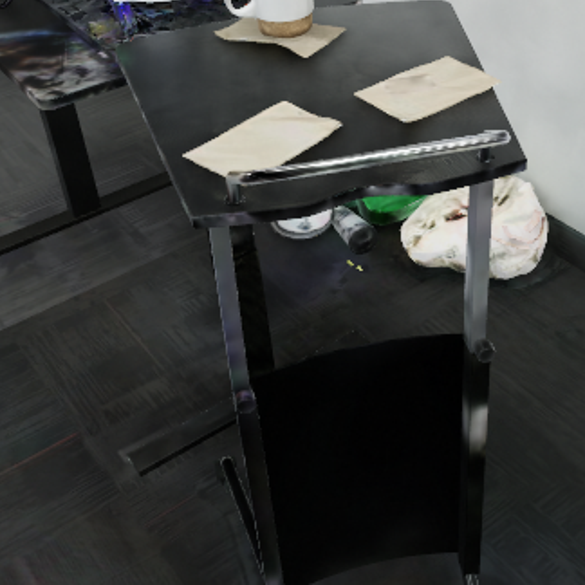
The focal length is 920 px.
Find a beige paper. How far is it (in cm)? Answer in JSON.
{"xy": [268, 132], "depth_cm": 111.4}
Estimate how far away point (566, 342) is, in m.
2.213
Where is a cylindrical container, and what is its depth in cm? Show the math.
Pixel: (356, 235)
Endpoints: (330, 215), (373, 247)
Size in the image = sqrt((373 - 330)**2 + (247 - 215)**2) = 54 px
Physical size ~ 15.7 cm
Depth = focal length * physical size / size in the image = 920 * 15.7 / 54 = 267.5 cm
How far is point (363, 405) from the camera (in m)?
1.360
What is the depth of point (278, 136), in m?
1.106
